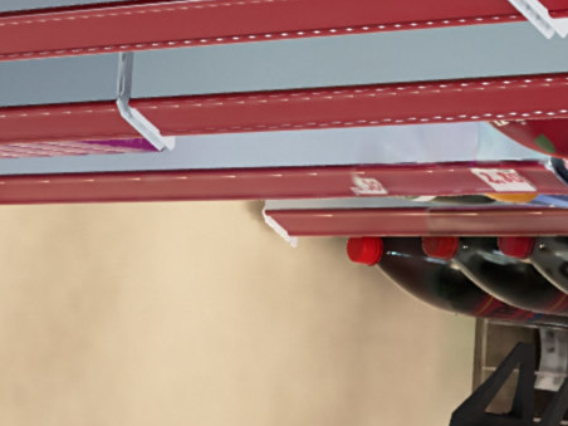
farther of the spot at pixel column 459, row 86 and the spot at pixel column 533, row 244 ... The spot at pixel column 533, row 244.
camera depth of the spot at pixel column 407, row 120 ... 3.0 m.
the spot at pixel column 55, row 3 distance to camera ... 2.7 m.
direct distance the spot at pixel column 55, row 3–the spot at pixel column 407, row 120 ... 0.4 m.
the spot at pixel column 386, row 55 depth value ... 3.0 m.
